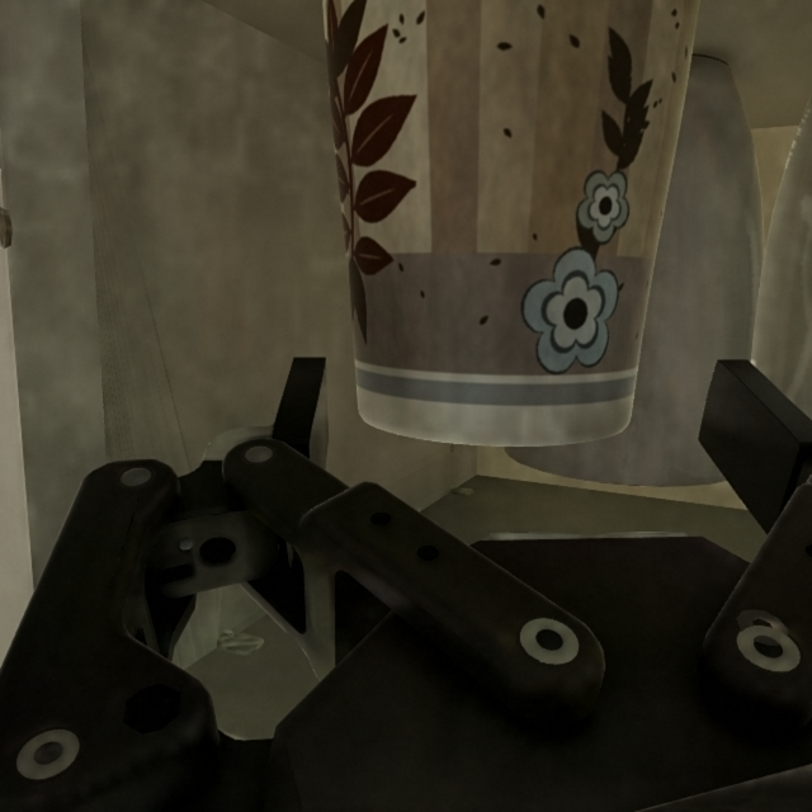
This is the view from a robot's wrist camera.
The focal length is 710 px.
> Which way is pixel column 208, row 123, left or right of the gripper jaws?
left
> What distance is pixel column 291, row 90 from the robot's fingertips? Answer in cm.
13.6 centimeters
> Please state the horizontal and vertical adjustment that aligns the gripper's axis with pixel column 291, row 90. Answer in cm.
left: 6.1 centimeters, up: 4.8 centimeters
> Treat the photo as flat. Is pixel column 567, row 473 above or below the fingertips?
below
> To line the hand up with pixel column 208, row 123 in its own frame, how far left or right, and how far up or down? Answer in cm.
left: 8.1 centimeters, up: 4.4 centimeters
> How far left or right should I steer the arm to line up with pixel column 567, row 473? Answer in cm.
right: 3.5 centimeters
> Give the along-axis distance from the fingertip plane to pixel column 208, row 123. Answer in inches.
2.8 inches
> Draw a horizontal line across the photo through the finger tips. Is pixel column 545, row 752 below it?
yes
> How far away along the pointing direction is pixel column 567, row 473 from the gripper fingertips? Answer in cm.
5.5 centimeters
